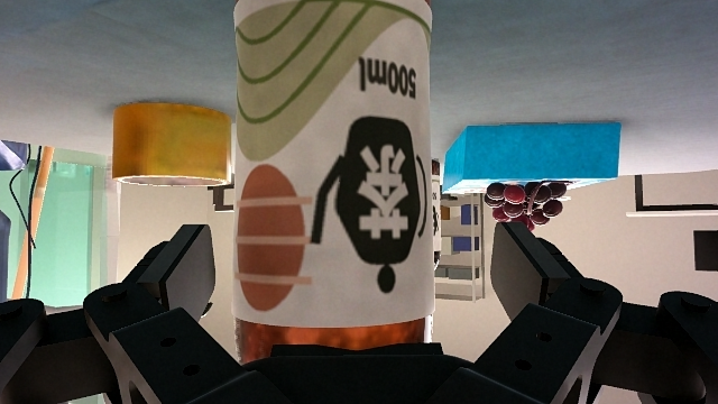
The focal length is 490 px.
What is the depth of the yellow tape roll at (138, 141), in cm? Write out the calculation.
Physical size ≈ 8.6 cm
Opposite edges: (113, 144), (230, 144)
Size in the image = 230 - 113 = 117 px
Depth = focal length · physical size / size in the image = 490 · 8.6 / 117 = 36.0 cm
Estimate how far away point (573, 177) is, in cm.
43.6
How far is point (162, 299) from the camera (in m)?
0.112
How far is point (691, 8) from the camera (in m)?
0.212
